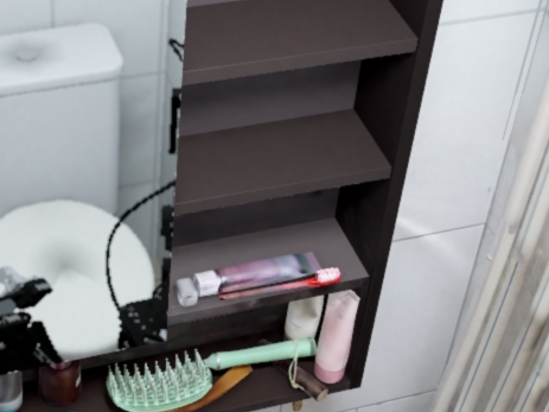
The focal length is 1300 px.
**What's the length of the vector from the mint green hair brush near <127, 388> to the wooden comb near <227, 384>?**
~0.12 m

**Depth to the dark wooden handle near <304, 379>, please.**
Looks like 1.59 m.

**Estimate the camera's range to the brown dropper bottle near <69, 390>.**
Around 1.53 m.

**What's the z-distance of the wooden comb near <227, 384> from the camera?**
About 1.58 m from the camera.

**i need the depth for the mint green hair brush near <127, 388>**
Close to 1.55 m.

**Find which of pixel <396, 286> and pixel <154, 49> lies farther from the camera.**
Pixel <396, 286> is deeper.

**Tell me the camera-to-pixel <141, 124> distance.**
Somewhere near 1.22 m.

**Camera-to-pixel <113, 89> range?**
It's 1.18 m away.

